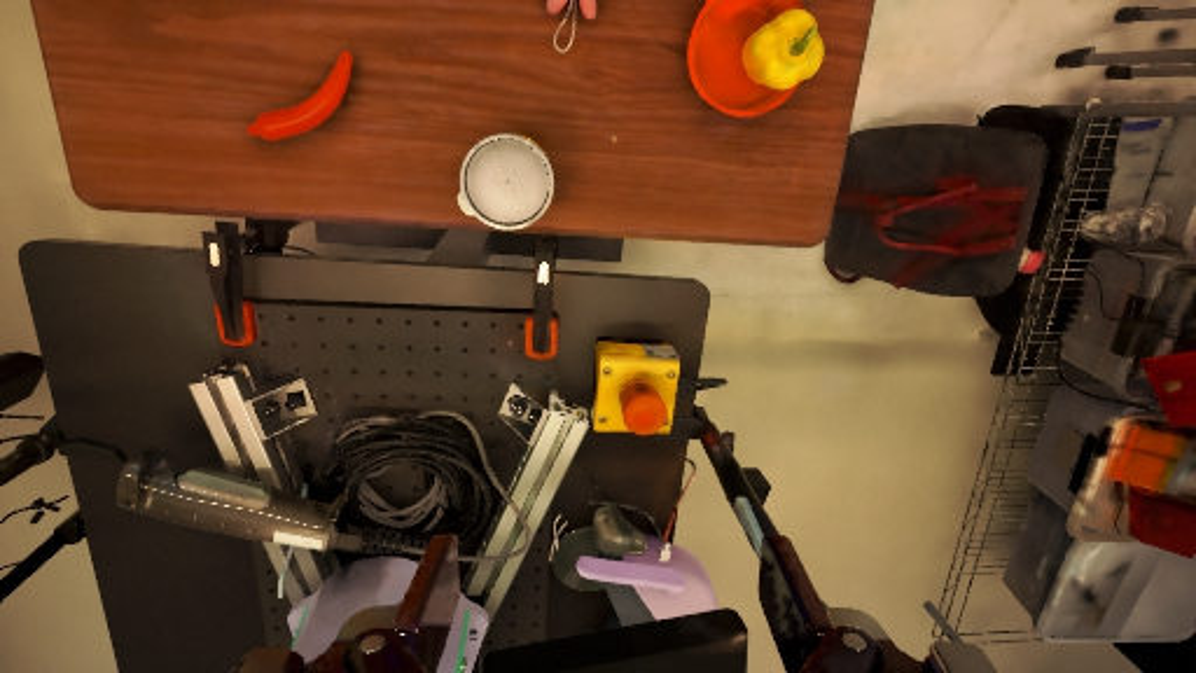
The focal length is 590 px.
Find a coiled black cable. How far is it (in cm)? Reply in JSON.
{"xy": [459, 449], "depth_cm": 56.9}
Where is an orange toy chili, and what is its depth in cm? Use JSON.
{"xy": [335, 87], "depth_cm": 42.1}
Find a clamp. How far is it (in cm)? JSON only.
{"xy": [547, 347], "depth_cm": 54.2}
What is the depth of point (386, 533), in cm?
56.0
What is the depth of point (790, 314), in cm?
135.3
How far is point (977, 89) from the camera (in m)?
1.217
